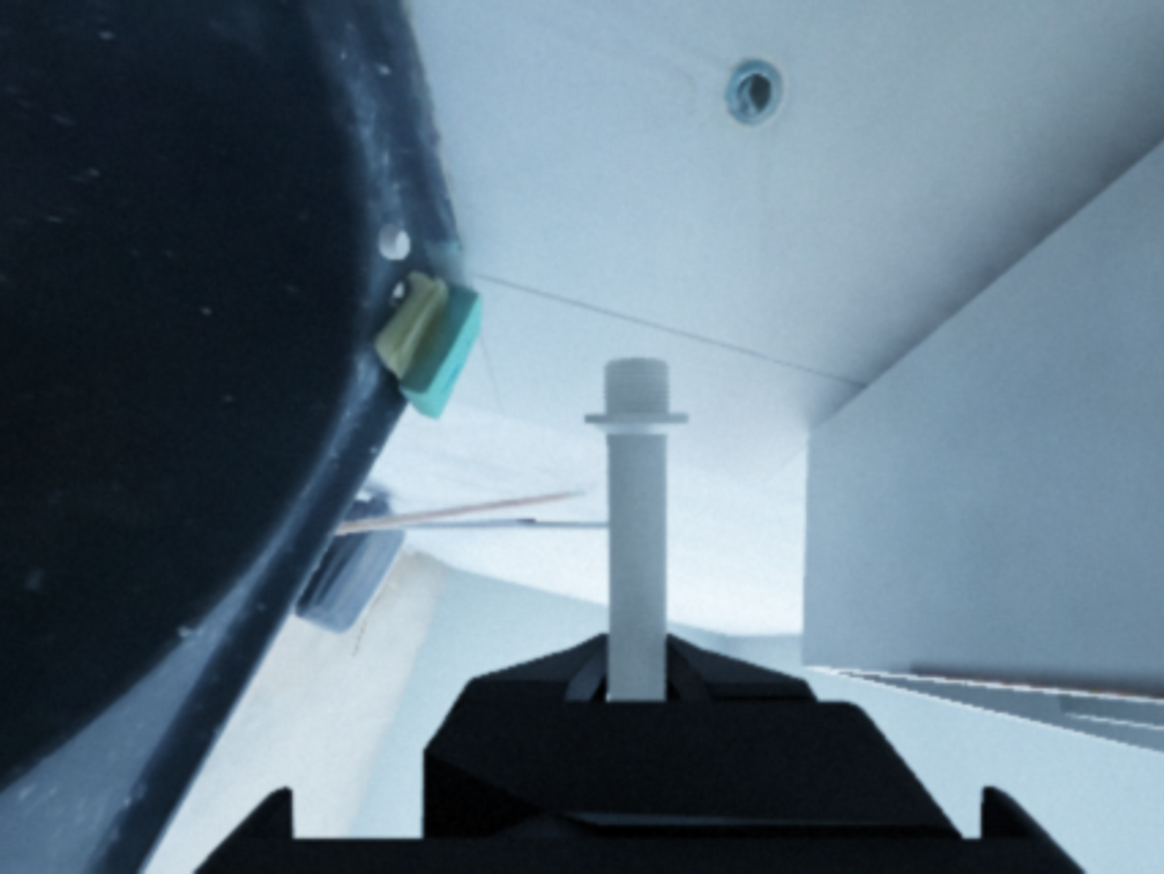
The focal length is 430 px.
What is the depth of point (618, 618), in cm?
12.8
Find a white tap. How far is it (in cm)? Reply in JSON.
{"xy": [632, 441], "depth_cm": 12.4}
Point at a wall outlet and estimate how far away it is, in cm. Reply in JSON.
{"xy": [766, 96], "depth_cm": 27.8}
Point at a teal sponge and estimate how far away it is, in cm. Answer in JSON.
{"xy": [435, 372], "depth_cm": 36.9}
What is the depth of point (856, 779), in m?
0.056
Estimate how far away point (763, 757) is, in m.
0.061
